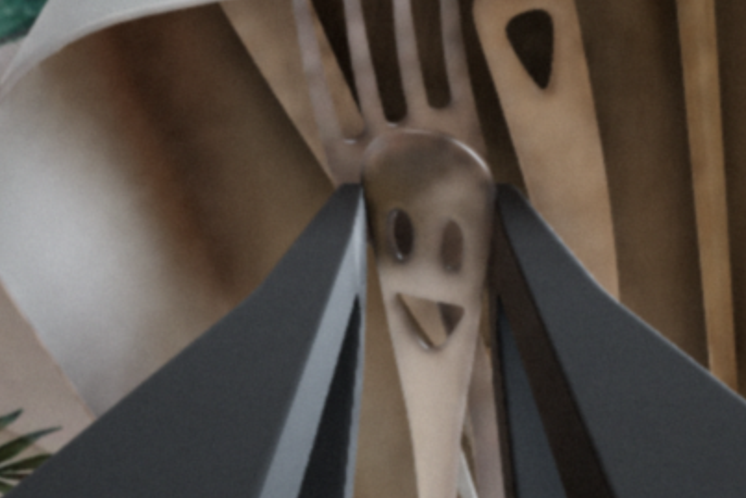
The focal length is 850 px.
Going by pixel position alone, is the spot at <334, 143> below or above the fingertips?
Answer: Above.
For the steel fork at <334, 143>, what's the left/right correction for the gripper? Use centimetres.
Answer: Left: 1.5 centimeters.
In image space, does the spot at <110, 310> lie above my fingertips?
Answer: No.
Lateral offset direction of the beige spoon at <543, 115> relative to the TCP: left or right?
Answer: Right.
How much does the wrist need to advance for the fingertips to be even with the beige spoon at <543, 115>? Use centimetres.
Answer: About 2.2 centimeters.
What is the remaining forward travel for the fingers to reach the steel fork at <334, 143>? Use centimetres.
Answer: About 2.5 centimeters.
